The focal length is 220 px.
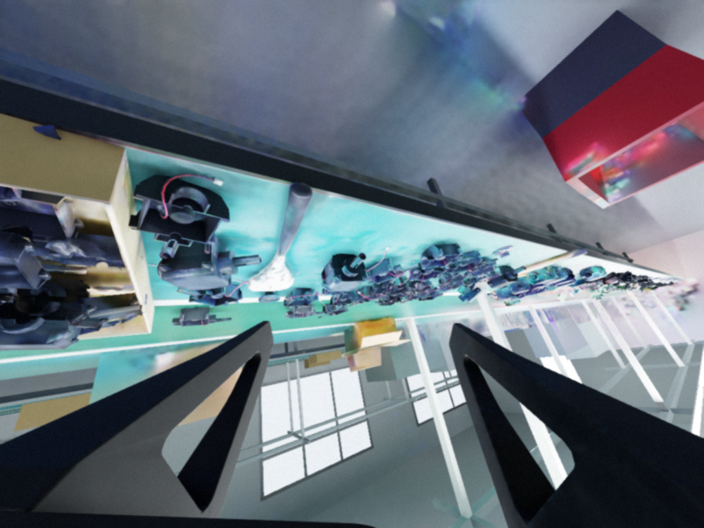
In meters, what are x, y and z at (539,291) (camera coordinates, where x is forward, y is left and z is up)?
(1.085, -0.907, -0.135)

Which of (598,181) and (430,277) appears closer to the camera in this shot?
(430,277)

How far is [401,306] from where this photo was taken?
1040 mm

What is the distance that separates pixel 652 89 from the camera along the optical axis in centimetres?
68.7

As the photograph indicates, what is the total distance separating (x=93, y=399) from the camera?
69.0cm

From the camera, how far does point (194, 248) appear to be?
0.279 metres

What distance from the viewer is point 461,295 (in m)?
0.800

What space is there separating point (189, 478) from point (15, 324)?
32.2 cm

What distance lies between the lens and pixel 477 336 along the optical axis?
9.0cm

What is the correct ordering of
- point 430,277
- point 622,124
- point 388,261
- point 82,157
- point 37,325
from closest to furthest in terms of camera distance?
point 82,157 < point 37,325 < point 388,261 < point 430,277 < point 622,124

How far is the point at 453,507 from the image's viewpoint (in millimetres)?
1156

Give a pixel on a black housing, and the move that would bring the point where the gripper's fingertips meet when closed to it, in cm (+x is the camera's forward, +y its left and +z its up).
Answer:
[163,194], offset (7.5, 16.2, 9.2)

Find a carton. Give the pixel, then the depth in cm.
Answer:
[371,340], 109.9 cm

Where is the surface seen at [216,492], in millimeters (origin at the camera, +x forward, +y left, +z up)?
(73, 44, -74)

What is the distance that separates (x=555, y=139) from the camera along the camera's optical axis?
885mm

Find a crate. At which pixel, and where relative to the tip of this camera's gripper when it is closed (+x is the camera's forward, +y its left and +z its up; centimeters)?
(648, 133), offset (57.0, -89.9, 43.1)

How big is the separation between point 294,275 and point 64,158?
1.110ft

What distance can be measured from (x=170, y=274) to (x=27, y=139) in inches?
5.95

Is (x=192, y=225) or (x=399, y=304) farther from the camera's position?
(x=399, y=304)

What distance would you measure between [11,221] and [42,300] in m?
0.143
